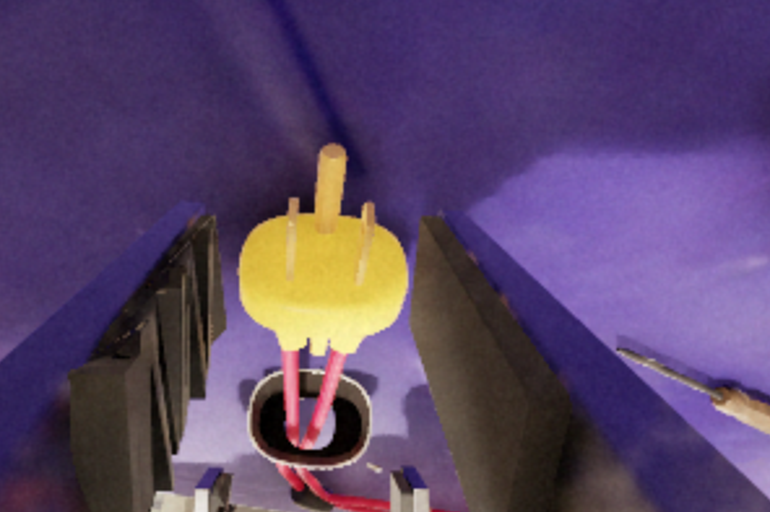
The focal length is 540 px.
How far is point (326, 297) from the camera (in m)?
0.10
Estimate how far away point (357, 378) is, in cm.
16.6
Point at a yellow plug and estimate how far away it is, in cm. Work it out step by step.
Pixel: (300, 284)
Opposite edges: (280, 216), (388, 324)
Span in the image = √((388 − 280)² + (324 − 216)²) = 153 px
Real span ≈ 3.0 cm
Distance = focal length × real span / span in the image = 540 × 3.0 / 153 = 10.6 cm
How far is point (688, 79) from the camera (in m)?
0.09
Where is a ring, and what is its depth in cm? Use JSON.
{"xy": [349, 430], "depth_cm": 16.6}
